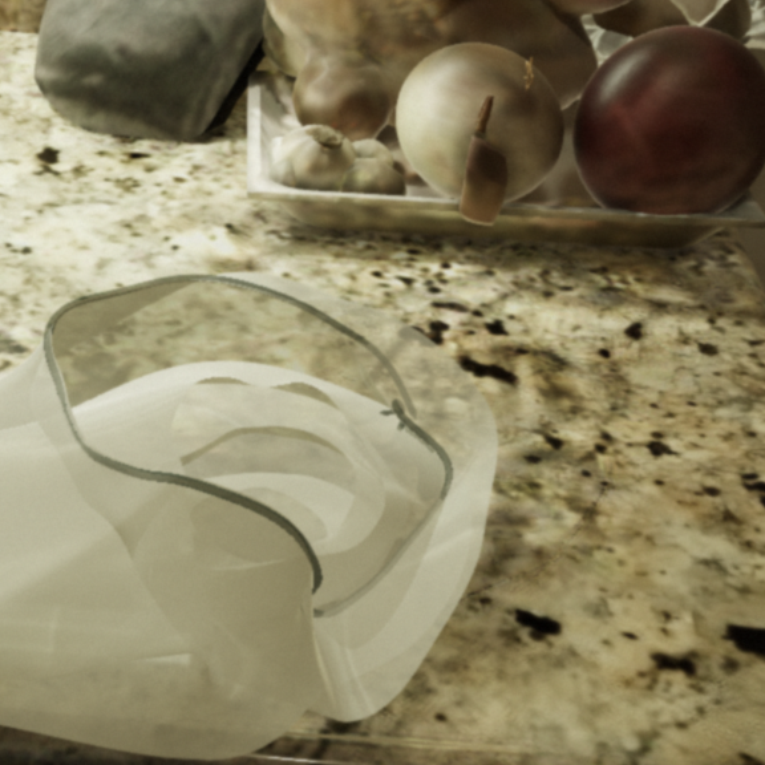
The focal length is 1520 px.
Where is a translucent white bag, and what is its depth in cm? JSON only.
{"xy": [130, 573], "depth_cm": 46.0}
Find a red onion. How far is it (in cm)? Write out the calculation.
Location: (701, 121)
Edge pixels: (674, 26), (674, 214)
Size in the image = 214 - 26 = 188 px
True size ≈ 9.6 cm
Distance = focal length · true size / size in the image = 1520 · 9.6 / 188 = 77.6 cm
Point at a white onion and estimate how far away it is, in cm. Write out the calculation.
Location: (497, 101)
Edge pixels: (426, 58), (535, 187)
Size in the image = √((535 - 426)² + (187 - 58)²) = 169 px
True size ≈ 8.8 cm
Distance = focal length · true size / size in the image = 1520 · 8.8 / 169 = 79.1 cm
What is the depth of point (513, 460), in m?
0.637
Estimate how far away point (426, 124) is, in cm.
78.0
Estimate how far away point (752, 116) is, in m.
0.774
